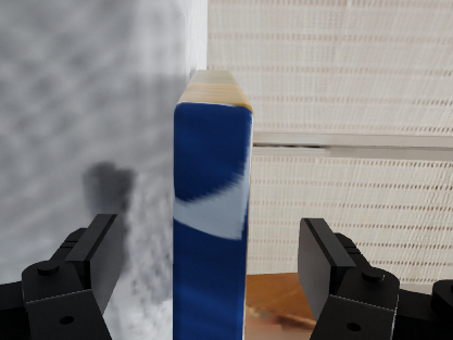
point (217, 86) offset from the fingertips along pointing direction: 0.031 metres
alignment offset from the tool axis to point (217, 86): Right: 0.003 metres / up: 0.050 metres
